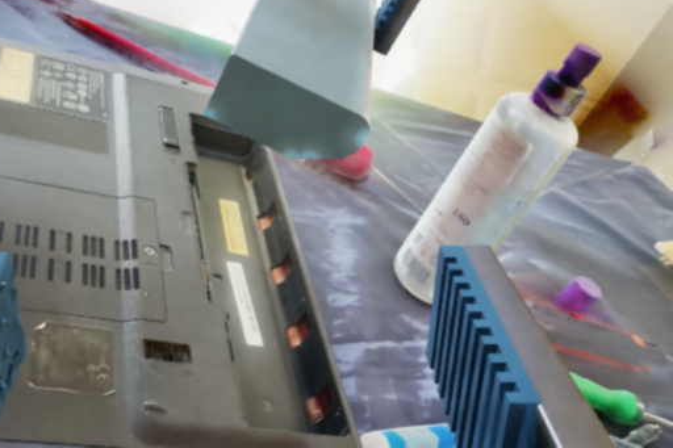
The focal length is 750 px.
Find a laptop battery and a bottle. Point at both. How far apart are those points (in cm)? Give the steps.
Laptop battery: at (312, 71), depth ~ 22.2 cm
Bottle: at (531, 143), depth ~ 39.5 cm
Difference in the image plane ~ 13.0 cm
Depth difference = 39.5 - 22.2 = 17.3 cm
Distance = sqrt(difference in the image plane**2 + depth difference**2) = sqrt(13.0**2 + 17.3**2) = 21.6 cm
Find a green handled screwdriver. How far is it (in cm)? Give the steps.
Position in the image: (614, 402)
Opposite edges: (613, 420), (624, 390)
Size in pixels = sqrt((624 - 613)**2 + (420 - 390)**2) = 32 px
Actual size ~ 1.9 cm
Depth = focal length * actual size / size in pixels = 750 * 1.9 / 32 = 44.5 cm
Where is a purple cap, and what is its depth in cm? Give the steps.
Position in the image: (586, 294)
Opposite edges: (565, 309), (594, 281)
Size in pixels = sqrt((594 - 565)**2 + (309 - 281)**2) = 40 px
Actual size ~ 2.9 cm
Depth = focal length * actual size / size in pixels = 750 * 2.9 / 40 = 54.4 cm
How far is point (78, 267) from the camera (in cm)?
31.6
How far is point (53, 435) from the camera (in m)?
0.25
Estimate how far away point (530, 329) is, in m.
0.11
